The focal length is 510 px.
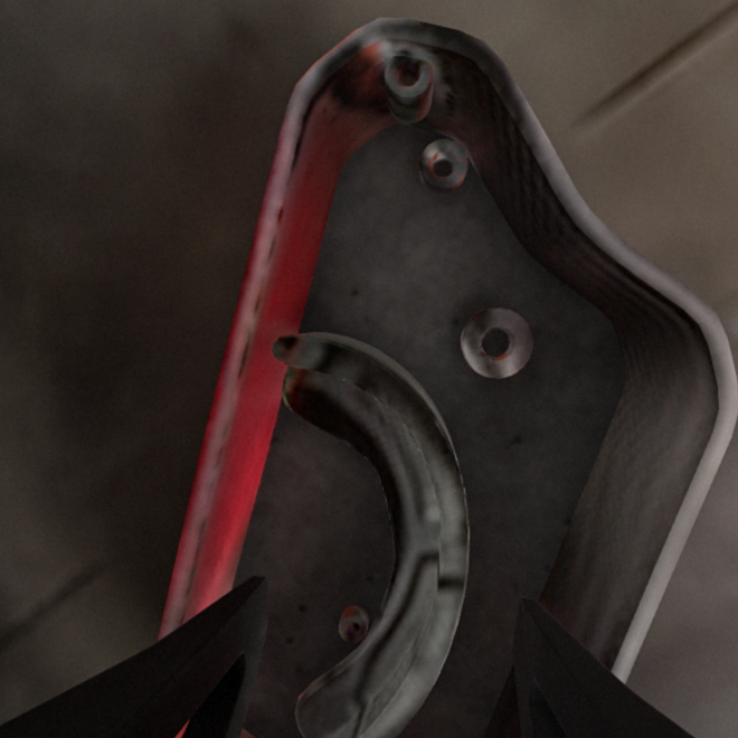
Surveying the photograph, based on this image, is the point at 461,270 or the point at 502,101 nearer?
the point at 502,101

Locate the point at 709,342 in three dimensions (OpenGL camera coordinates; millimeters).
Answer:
(60, 5, -88)

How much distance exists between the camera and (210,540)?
11.0cm

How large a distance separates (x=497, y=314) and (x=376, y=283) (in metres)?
0.032

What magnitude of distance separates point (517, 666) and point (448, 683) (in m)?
0.052

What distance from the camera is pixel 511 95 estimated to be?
0.286 ft

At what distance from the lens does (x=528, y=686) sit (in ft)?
0.306

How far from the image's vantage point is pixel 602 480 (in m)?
0.127

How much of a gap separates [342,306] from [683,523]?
0.090m

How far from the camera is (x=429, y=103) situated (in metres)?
0.103

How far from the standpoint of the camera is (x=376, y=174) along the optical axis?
133 mm

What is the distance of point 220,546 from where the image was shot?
0.392 feet

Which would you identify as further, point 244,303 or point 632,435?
point 632,435

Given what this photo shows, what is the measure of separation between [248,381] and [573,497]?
91 mm

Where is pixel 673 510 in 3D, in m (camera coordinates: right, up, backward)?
(0.057, -0.026, -0.093)

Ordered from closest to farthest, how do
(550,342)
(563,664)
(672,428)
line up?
(563,664)
(672,428)
(550,342)

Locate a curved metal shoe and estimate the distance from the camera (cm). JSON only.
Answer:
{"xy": [414, 462], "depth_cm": 11.8}

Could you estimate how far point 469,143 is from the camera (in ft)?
0.400
